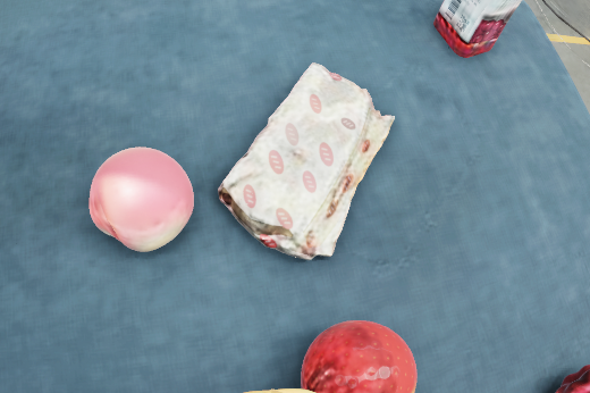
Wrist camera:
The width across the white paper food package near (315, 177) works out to 9 centimeters.
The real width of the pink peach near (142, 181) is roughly 7 centimeters.
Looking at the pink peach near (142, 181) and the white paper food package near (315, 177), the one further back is the white paper food package.
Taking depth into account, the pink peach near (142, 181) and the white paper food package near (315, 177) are 12 centimeters apart.
